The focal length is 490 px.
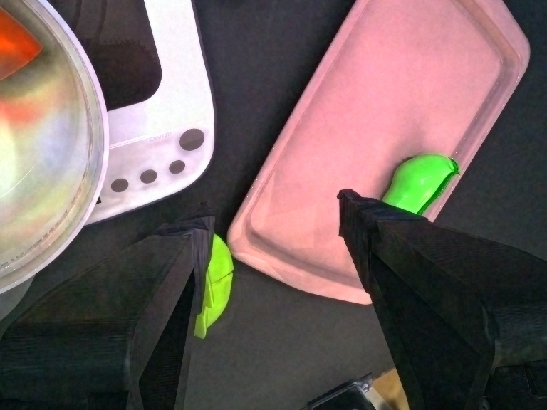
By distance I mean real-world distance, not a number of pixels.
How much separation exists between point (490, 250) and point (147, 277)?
0.066 m

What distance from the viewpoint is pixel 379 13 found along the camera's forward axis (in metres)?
0.291

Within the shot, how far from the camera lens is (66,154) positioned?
0.204 m

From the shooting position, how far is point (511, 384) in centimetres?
7.2

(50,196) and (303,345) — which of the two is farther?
(303,345)

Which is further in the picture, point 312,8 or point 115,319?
point 312,8

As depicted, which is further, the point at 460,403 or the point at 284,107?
the point at 284,107

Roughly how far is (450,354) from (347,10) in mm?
227

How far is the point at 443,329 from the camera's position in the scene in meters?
0.115

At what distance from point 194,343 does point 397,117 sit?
7.91 inches

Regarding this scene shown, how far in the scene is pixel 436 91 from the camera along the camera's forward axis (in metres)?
0.332

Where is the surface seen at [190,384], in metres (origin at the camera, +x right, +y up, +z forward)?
(-0.057, -0.124, 0.342)

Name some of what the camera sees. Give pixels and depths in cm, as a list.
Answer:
- green vegetable (416, 178): 32.3 cm

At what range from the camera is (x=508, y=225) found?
42.9cm

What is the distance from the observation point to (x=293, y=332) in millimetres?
366

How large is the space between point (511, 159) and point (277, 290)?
21.8 cm

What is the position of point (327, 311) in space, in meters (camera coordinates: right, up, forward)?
(0.041, -0.080, 0.373)

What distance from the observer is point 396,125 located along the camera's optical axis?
328 mm
